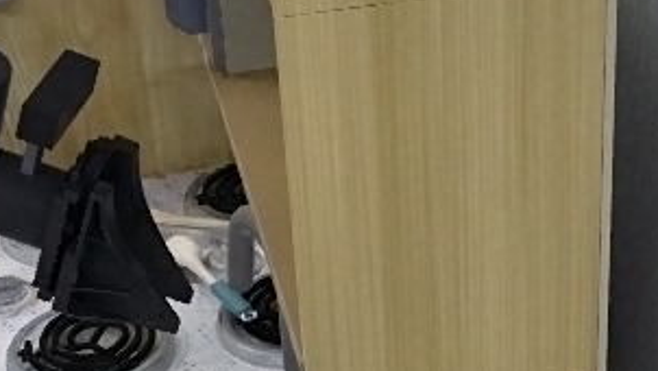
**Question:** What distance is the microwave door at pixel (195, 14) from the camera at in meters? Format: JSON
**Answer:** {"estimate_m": 1.130}

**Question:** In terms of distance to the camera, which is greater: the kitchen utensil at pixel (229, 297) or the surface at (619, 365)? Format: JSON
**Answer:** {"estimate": "kitchen utensil at pixel (229, 297)"}

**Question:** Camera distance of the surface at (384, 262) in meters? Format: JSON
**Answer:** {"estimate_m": 0.786}

